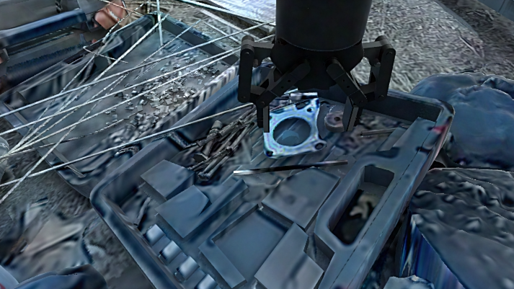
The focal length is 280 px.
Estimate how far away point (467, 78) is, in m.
0.38
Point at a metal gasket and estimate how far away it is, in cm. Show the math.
Pixel: (290, 112)
Edges: (263, 134), (316, 125)
Span in pixels = √((316 − 263)² + (134 − 125)²) = 54 px
Real span ≈ 6.8 cm
Distance = focal length × real span ÷ span in pixels = 280 × 6.8 ÷ 54 = 35.3 cm
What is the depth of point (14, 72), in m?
0.46
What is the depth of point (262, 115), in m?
0.30
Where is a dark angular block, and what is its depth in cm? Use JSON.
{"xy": [472, 236], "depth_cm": 21.5}
